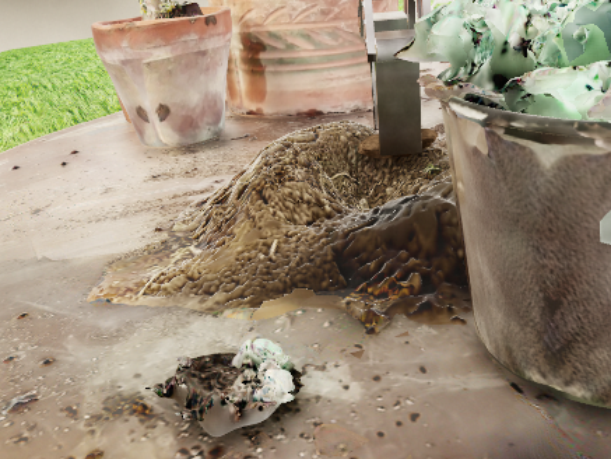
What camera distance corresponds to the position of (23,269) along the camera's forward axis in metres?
0.414

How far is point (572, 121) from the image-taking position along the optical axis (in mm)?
203

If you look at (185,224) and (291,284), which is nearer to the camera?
(291,284)

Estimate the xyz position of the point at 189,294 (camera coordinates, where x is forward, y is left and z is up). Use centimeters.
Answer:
(35.4, 5.6, -3.1)

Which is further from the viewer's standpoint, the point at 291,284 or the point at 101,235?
the point at 101,235

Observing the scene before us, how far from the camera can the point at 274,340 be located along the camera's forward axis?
1.014 ft

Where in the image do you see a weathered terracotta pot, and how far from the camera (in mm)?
[165,79], 578 mm

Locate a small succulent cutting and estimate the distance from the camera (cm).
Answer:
(221, 388), 26.0 cm

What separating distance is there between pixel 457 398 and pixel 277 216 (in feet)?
0.525

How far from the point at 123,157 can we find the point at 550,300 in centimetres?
44.3

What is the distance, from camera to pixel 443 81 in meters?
0.269

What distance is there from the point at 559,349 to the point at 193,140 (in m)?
0.423

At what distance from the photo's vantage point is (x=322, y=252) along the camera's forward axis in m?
0.359

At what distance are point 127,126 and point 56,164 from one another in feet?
0.409

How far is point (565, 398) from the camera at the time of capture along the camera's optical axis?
0.256 metres

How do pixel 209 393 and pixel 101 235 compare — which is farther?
pixel 101 235

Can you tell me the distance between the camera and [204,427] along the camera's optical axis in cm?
25.4

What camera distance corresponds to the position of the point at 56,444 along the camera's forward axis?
0.870 ft

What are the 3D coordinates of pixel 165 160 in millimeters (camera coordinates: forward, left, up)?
(581, 110, 55)
